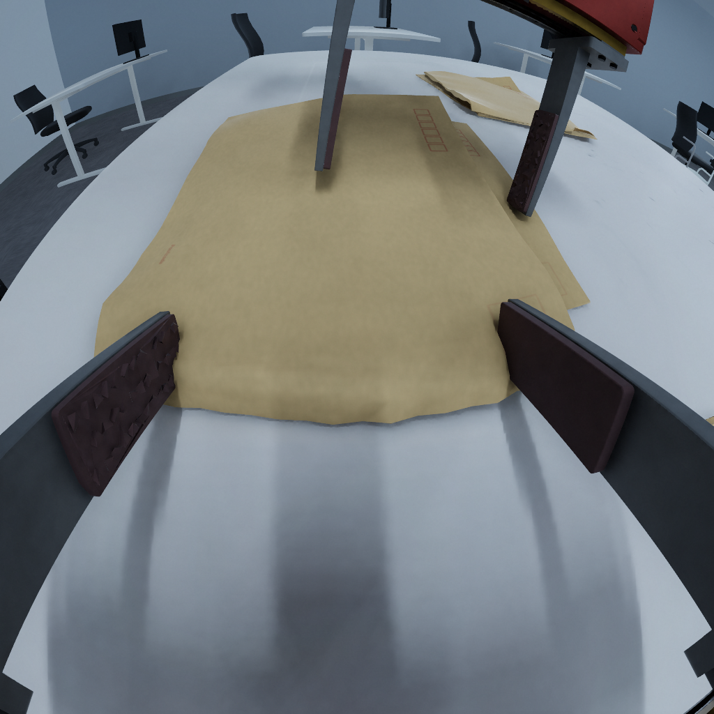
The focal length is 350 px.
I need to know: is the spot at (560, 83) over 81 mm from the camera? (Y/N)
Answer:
Y
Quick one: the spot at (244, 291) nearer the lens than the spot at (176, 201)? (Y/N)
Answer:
Y
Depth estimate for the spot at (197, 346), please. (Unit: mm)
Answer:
95 mm
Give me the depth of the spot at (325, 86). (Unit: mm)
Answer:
111 mm
